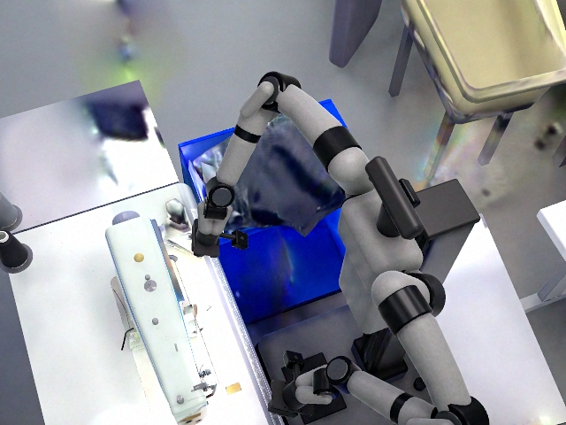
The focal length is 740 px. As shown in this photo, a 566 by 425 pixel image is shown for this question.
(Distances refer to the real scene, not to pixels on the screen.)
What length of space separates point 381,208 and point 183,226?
0.753 meters

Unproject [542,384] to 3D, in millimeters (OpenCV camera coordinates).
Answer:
(753, 499, 2138)

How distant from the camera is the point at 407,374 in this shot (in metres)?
2.430

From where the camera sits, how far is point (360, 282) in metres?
1.704

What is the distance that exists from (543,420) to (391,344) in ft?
1.555

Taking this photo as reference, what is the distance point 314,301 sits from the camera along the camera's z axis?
2762 mm

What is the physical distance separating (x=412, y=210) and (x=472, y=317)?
0.967m

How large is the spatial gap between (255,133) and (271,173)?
1.533ft

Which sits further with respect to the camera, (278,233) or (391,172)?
(278,233)

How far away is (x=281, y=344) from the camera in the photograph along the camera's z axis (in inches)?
97.14

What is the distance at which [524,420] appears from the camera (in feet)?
6.841

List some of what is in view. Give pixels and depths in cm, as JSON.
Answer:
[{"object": "black thread cone", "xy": [8, 258], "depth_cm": 175.3}, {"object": "white sewing machine", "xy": [158, 278], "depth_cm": 173.3}]

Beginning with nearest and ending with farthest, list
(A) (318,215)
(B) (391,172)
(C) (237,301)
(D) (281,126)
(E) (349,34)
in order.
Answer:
(B) (391,172), (A) (318,215), (D) (281,126), (C) (237,301), (E) (349,34)

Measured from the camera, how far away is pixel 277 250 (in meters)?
2.830

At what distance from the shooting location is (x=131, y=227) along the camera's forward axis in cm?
179.7

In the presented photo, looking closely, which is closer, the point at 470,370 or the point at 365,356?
the point at 470,370

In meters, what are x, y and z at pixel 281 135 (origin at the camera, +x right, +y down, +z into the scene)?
(-0.004, -0.233, 2.221)

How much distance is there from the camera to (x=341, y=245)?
9.150 ft
